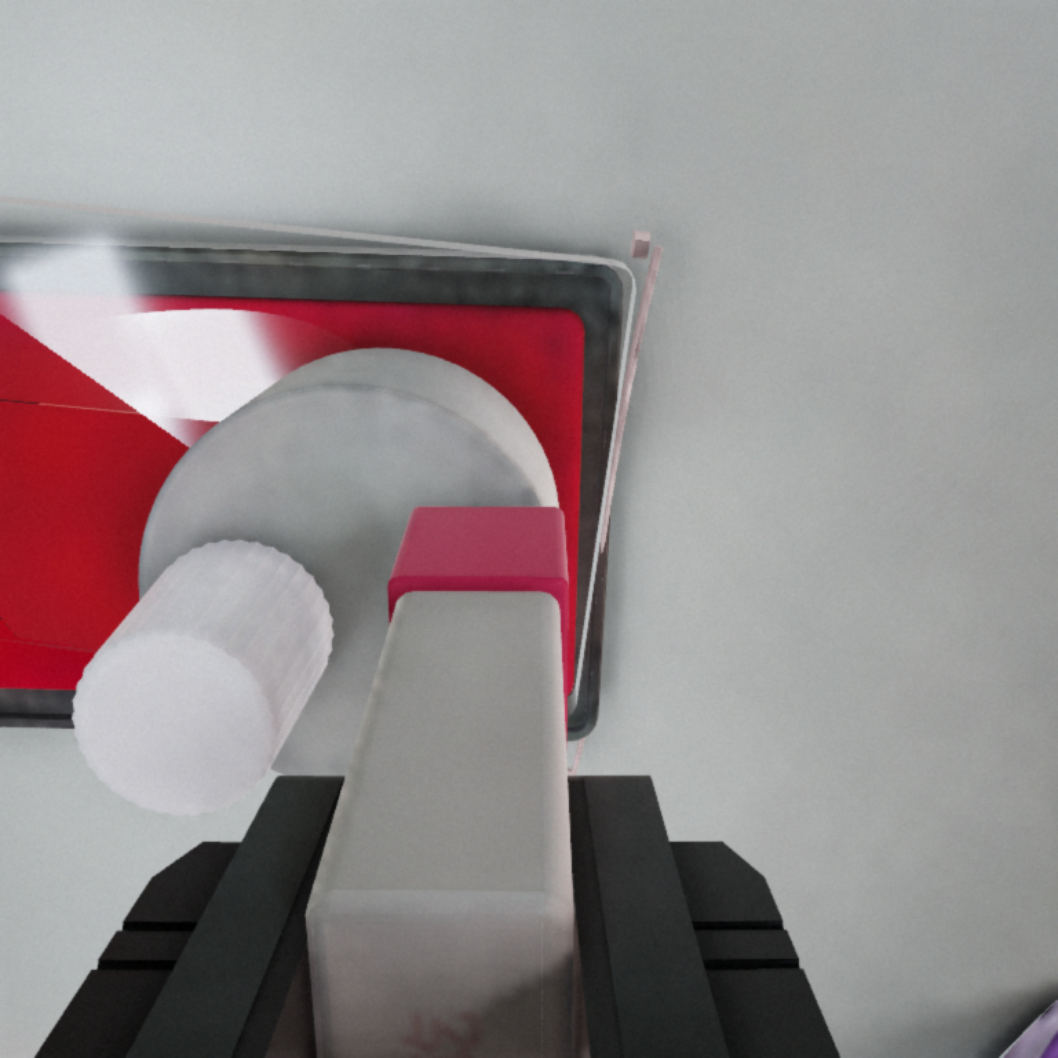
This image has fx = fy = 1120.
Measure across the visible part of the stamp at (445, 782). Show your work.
True size ≈ 1.4 cm
Endpoints: (343, 782), (567, 782)
Size in pixels = 567 - 343 = 224 px
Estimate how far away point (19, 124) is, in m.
0.174
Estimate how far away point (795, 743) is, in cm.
21.0
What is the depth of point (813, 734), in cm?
21.0
